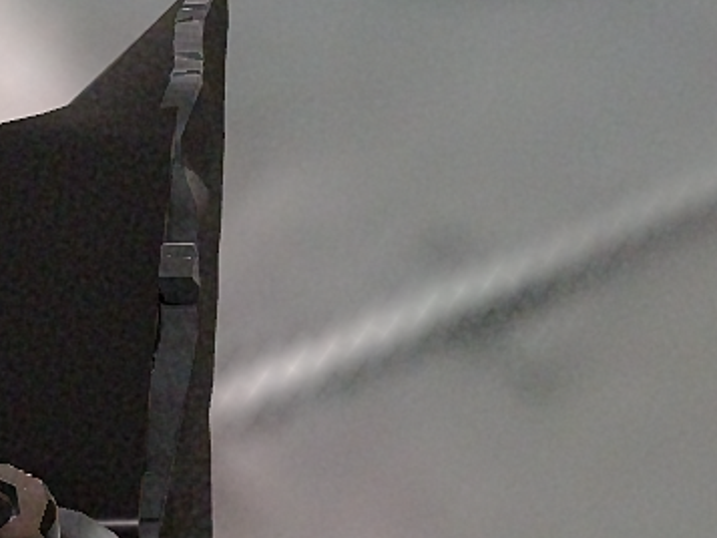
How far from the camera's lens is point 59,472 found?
75mm

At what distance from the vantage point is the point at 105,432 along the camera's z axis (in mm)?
77

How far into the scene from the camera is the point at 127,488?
7.5 centimetres

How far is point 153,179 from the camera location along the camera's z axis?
0.305ft

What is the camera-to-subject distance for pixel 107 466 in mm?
76

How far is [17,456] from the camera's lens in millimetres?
76

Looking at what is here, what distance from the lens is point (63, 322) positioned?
0.084 metres

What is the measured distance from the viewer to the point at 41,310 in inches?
3.32
